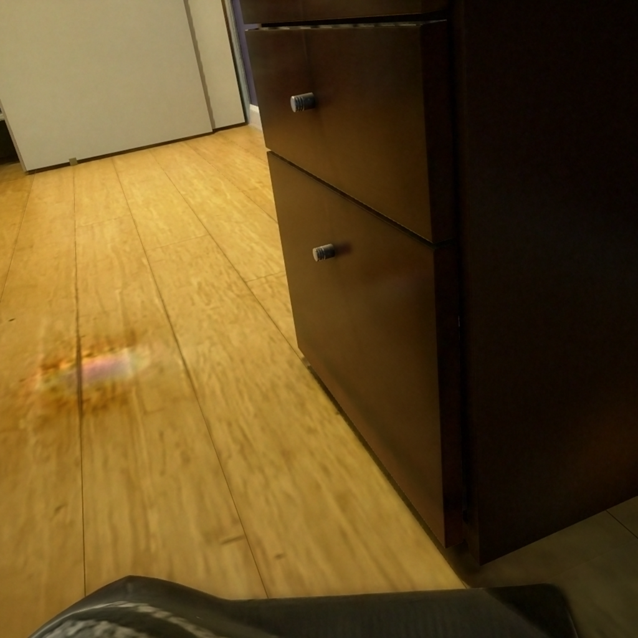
The range offset of pixel x=247, y=369 beyond pixel x=589, y=85 is 443 mm.
The depth of pixel x=312, y=326 is 656 mm.
The estimated depth of pixel x=294, y=485 from the camera is 572 mm.
